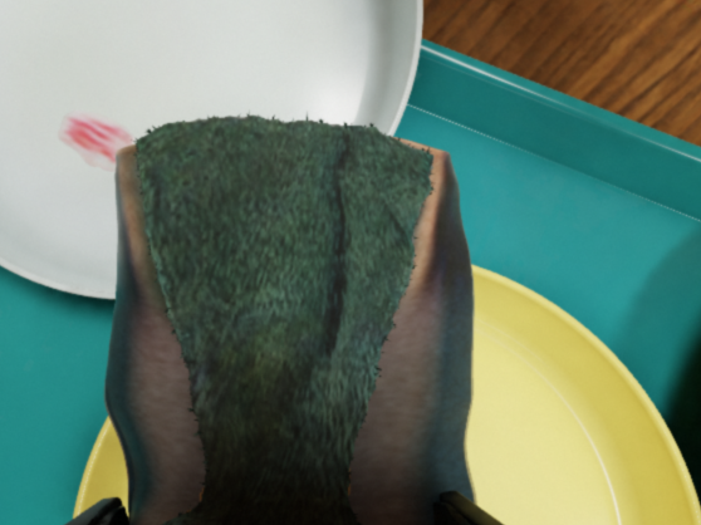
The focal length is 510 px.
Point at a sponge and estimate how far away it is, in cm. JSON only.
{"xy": [313, 521], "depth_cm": 7.8}
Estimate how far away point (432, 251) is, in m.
0.086
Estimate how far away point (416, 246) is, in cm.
8.3
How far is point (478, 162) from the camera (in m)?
0.194
